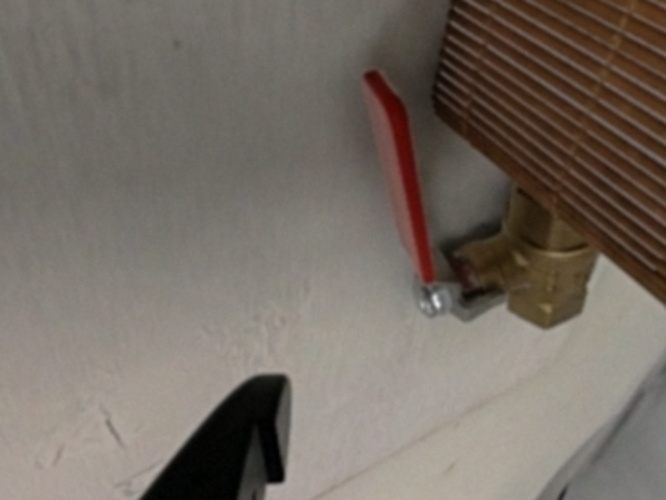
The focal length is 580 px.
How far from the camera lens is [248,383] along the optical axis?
0.066m

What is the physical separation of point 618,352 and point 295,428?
0.950 ft

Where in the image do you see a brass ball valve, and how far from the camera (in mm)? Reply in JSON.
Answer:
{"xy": [531, 252], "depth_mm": 154}

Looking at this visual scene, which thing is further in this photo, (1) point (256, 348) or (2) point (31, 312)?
(1) point (256, 348)

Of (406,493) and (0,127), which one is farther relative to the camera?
(406,493)

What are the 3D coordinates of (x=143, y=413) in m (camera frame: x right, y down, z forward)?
(-0.046, 0.040, 0.150)

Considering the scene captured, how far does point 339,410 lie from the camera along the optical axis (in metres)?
0.204

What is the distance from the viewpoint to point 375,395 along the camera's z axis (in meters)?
0.211

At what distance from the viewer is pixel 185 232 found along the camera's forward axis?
0.118m

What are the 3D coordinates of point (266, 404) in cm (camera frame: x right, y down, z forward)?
(-0.7, 1.6, 6.2)

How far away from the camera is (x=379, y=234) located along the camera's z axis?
150mm

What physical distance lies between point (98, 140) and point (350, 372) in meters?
0.118

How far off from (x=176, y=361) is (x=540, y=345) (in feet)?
0.608

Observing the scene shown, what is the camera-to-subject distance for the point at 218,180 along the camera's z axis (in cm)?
11.4

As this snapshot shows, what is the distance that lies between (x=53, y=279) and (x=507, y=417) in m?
0.306

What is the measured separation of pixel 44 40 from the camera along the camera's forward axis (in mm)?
83

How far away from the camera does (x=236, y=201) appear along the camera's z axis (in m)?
0.119

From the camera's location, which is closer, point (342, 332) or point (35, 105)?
point (35, 105)
